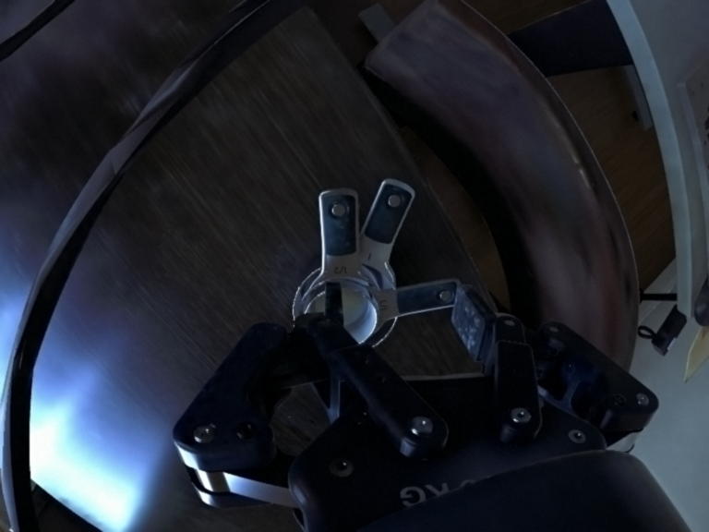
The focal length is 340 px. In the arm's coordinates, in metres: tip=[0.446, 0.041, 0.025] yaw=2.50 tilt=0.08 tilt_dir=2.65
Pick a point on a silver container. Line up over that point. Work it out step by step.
Silver container: pixel (372, 244)
Going straight down, the gripper lands at: (367, 244)
Gap right in the picture: about 0.004 m
Gap up in the picture: about 0.000 m
Picture right, in the arm's axes = (cos(yaw), sin(yaw)) = (cos(2.50), sin(2.50)) = (-0.801, 0.598)
Picture up, in the arm's axes = (-sin(yaw), cos(yaw)) = (-0.598, -0.801)
Move = gap right * picture right + gap up * picture up = 0.004 * (-0.801, 0.598) + 0.000 * (-0.598, -0.801) = (-0.003, 0.002) m
New position = tip + move = (0.446, 0.041) + (-0.003, 0.002) = (0.443, 0.043) m
Length of the move = sqrt((-0.003)^2 + 0.002^2) = 0.004 m
Lined up already (within 0.02 m)? 0.004 < 0.02, so yes
